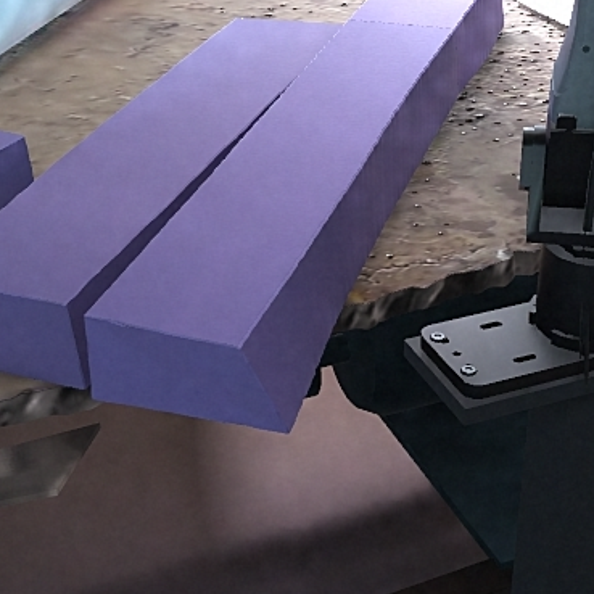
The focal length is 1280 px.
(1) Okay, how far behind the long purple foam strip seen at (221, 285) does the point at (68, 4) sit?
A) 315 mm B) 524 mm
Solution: B
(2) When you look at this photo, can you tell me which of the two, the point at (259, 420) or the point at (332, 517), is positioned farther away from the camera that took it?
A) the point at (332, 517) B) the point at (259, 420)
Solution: A
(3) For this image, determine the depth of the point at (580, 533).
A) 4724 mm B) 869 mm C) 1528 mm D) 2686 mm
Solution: B
